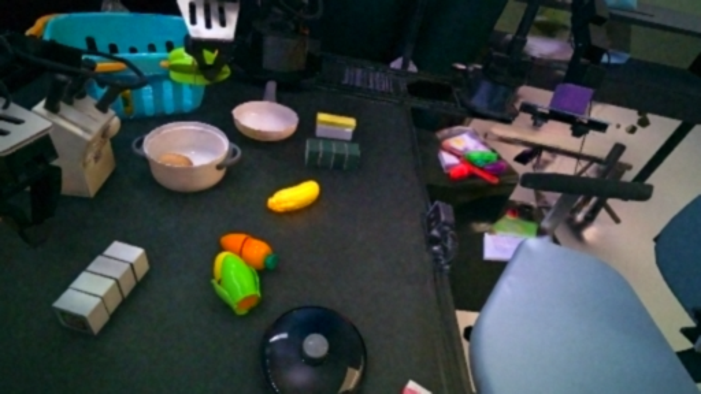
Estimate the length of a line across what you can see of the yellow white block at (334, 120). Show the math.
Physical span ≈ 7.7 cm
Endpoints: (316, 118), (355, 124)
Span in pixels = √((355 - 316)² + (124 - 118)²) = 39 px
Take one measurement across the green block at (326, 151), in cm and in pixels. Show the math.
Physical span ≈ 5.0 cm
Endpoints: (326, 139), (326, 168)
Span in pixels = 168 - 139 = 29 px
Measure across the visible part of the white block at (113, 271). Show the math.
Physical span ≈ 5.0 cm
Endpoints: (95, 258), (134, 286)
Span in pixels = √((134 - 95)² + (286 - 258)²) = 48 px
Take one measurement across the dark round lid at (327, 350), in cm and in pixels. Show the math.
Physical span ≈ 11.7 cm
Endpoints: (259, 350), (366, 350)
Span in pixels = 366 - 259 = 107 px
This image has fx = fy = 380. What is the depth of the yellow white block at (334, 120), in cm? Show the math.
Depth = focal length × physical span / span in pixels = 380 × 7.7 / 39 = 75.0 cm
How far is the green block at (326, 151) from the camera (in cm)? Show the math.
Depth = focal length × physical span / span in pixels = 380 × 5.0 / 29 = 65.5 cm
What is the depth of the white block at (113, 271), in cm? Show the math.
Depth = focal length × physical span / span in pixels = 380 × 5.0 / 48 = 39.6 cm
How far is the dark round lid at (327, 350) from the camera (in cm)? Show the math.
Depth = focal length × physical span / span in pixels = 380 × 11.7 / 107 = 41.6 cm
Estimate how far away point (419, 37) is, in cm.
102.3
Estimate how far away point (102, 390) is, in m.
0.358
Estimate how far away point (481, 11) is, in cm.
104.3
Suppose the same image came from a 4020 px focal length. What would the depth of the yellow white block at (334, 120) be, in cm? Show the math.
Depth = focal length × physical span / span in pixels = 4020 × 7.7 / 39 = 793.7 cm
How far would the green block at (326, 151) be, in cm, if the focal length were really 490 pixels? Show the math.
Depth = focal length × physical span / span in pixels = 490 × 5.0 / 29 = 84.5 cm
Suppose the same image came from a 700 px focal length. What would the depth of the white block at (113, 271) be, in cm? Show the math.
Depth = focal length × physical span / span in pixels = 700 × 5.0 / 48 = 72.9 cm
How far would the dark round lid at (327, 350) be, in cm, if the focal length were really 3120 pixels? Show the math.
Depth = focal length × physical span / span in pixels = 3120 × 11.7 / 107 = 341.2 cm
